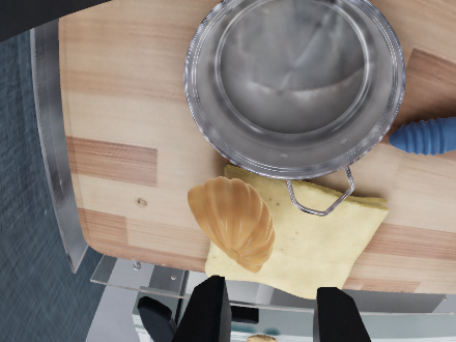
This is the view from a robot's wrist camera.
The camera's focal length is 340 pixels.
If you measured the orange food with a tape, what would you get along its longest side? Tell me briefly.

About 52 mm.

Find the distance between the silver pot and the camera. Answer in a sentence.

Its depth is about 166 mm.

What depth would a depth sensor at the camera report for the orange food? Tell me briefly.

Close to 164 mm.

